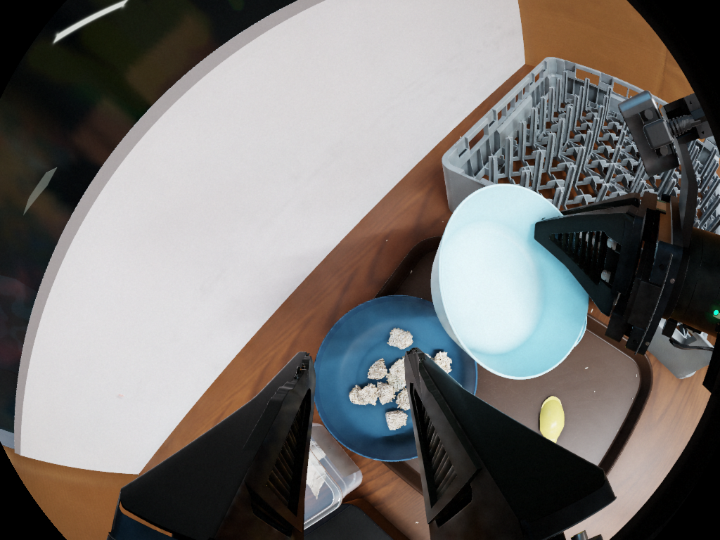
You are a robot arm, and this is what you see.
**i need the depth for the grey dishwasher rack at x=593, y=96
(Unit: centimeters) No need to be exact. Format: JSON**
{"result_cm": 38}

**How far are the light blue bowl at x=484, y=261 and the spot at pixel x=574, y=413 from each other (centimeters)? No need to be exact. Format: JSON**
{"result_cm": 25}

**For the pale yellow spoon at x=549, y=414 and the light blue bowl at x=484, y=261, which is farther from the camera? Format: JSON**
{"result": "pale yellow spoon"}

**What's nearer the camera in this picture, the spot at pixel x=528, y=313 or the spot at pixel x=574, y=413? Format: JSON**
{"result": "spot at pixel x=528, y=313"}

**Tell me the distance from the camera to the spot at pixel x=524, y=72. (Unit: centimeters) No need to be exact. Format: JSON**
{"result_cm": 54}

